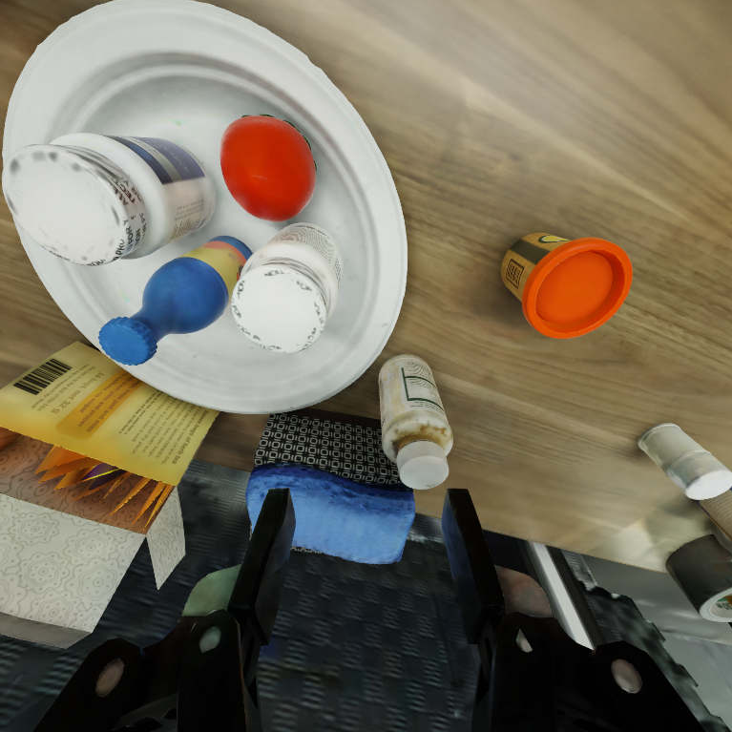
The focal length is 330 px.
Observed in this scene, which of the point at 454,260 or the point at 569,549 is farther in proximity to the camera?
the point at 569,549

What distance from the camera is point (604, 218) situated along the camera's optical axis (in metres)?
0.196

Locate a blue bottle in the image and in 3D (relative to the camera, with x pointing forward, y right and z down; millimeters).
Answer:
[171,294], at (134, -80, -29)

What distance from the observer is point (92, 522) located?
8.75 inches

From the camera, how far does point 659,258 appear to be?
20.9cm

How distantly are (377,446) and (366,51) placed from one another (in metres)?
0.231

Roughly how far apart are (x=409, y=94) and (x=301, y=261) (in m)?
0.107

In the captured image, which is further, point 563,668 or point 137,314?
point 137,314

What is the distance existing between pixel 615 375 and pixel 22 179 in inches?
13.81

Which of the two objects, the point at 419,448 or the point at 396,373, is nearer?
the point at 419,448

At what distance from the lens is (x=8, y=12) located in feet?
0.489

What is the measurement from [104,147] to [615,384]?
341 millimetres

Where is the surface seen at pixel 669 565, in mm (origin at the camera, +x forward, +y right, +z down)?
(398, 371, 244)

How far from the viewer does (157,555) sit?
218 mm

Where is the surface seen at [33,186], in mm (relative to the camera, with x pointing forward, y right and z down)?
(110, -112, -60)

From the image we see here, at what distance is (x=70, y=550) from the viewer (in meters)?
0.219

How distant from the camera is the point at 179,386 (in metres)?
0.234

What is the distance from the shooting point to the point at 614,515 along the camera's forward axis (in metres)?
0.355
